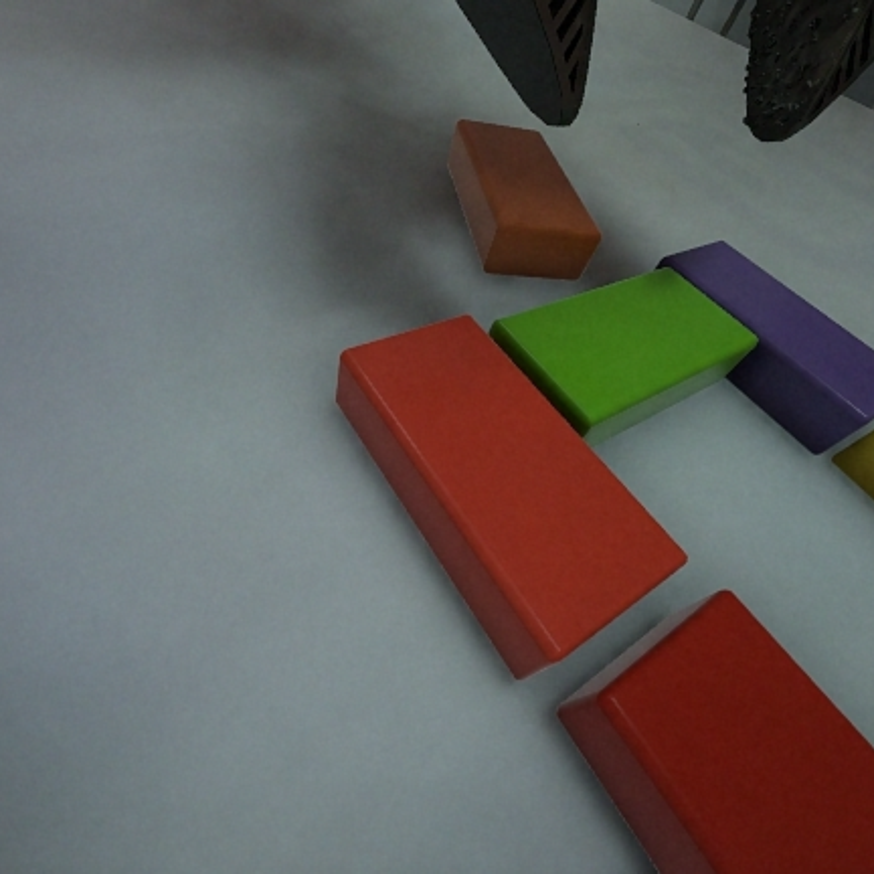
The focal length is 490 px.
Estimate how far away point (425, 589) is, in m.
0.080
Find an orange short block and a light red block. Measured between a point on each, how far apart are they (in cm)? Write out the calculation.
Orange short block: pixel (553, 223), depth ≈ 12.8 cm
Light red block: pixel (557, 504), depth ≈ 7.6 cm
Difference in the image plane ≈ 6.8 cm
Depth difference = 12.8 − 7.6 = 5.2 cm
Straight-line distance = √(difference in the image plane² + depth difference²) = √(6.8² + 5.2²) = 8.6 cm
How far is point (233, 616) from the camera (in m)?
0.073
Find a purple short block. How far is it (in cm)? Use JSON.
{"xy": [820, 411], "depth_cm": 11.2}
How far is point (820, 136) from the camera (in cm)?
27.7
